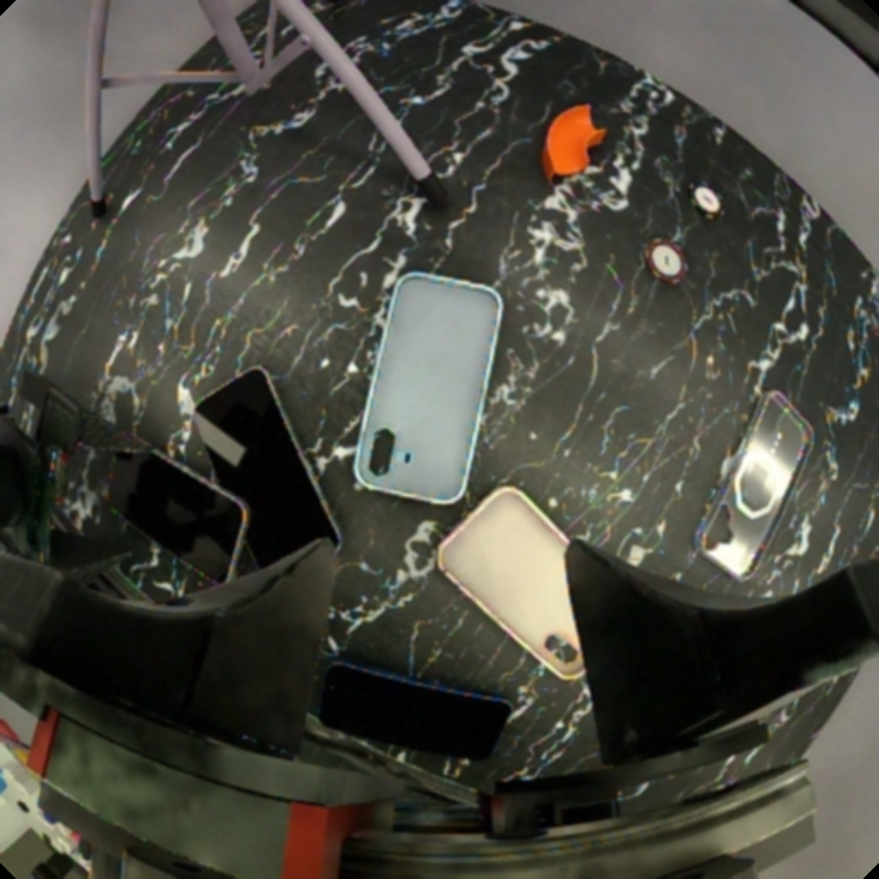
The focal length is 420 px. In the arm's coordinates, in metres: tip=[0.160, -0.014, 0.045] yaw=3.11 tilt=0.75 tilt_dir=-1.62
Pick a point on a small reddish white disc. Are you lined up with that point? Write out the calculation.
Small reddish white disc: at (661, 261)
Spot straight below the gripper: (448, 487)
Gap right in the picture ≈ 0.173 m
Gap up in the picture ≈ 0.172 m
Picture right, in the arm's axes = (cos(yaw), sin(yaw)) = (cos(3.11), sin(3.11)) = (-1.000, 0.032)
Picture up, in the arm's axes = (-sin(yaw), cos(yaw)) = (-0.032, -1.000)
Move = gap right * picture right + gap up * picture up = 0.173 * (-1.000, 0.032) + 0.172 * (-0.032, -1.000) = (-0.179, -0.166) m
Target = tip + move = (0.160, -0.014) + (-0.179, -0.166) = (-0.019, -0.180) m
Length of the move = sqrt((-0.179)^2 + (-0.166)^2) = 0.244 m
Lined up (within 0.02 m)? 0.244 >= 0.02, so no
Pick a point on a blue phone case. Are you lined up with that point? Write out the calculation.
Blue phone case: at (459, 354)
Spot straight below the gripper: (448, 487)
Gap right in the picture ≈ 0.008 m
Gap up in the picture ≈ 0.090 m
Picture right, in the arm's axes = (cos(yaw), sin(yaw)) = (cos(3.11), sin(3.11)) = (-1.000, 0.032)
Picture up, in the arm's axes = (-sin(yaw), cos(yaw)) = (-0.032, -1.000)
Move = gap right * picture right + gap up * picture up = 0.008 * (-1.000, 0.032) + 0.090 * (-0.032, -1.000) = (-0.011, -0.090) m
Target = tip + move = (0.160, -0.014) + (-0.011, -0.090) = (0.149, -0.104) m
Length of the move = sqrt((-0.011)^2 + (-0.090)^2) = 0.091 m
Lined up (within 0.02 m)? 0.091 >= 0.02, so no
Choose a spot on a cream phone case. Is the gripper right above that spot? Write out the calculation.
Cream phone case: at (503, 563)
Spot straight below the gripper: (448, 487)
Gap right in the picture ≈ 0.039 m
Gap up in the picture ≈ -0.055 m
Picture right, in the arm's axes = (cos(yaw), sin(yaw)) = (cos(3.11), sin(3.11)) = (-1.000, 0.032)
Picture up, in the arm's axes = (-sin(yaw), cos(yaw)) = (-0.032, -1.000)
Move = gap right * picture right + gap up * picture up = 0.039 * (-1.000, 0.032) + (-0.055) * (-0.032, -1.000) = (-0.037, 0.056) m
Target = tip + move = (0.160, -0.014) + (-0.037, 0.056) = (0.123, 0.042) m
Length of the move = sqrt((-0.037)^2 + 0.056^2) = 0.067 m
Lined up (within 0.02 m)? 0.067 >= 0.02, so no
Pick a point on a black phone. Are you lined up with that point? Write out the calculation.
Black phone: at (153, 486)
Spot straight below the gripper: (448, 487)
Gap right in the picture ≈ -0.231 m
Gap up in the picture ≈ -0.002 m
Picture right, in the arm's axes = (cos(yaw), sin(yaw)) = (cos(3.11), sin(3.11)) = (-1.000, 0.032)
Picture up, in the arm's axes = (-sin(yaw), cos(yaw)) = (-0.032, -1.000)
Move = gap right * picture right + gap up * picture up = -0.231 * (-1.000, 0.032) + (-0.002) * (-0.032, -1.000) = (0.231, -0.005) m
Target = tip + move = (0.160, -0.014) + (0.231, -0.005) = (0.391, -0.019) m
Length of the move = sqrt(0.231^2 + (-0.005)^2) = 0.231 m
Lined up (within 0.02 m)? 0.231 >= 0.02, so no
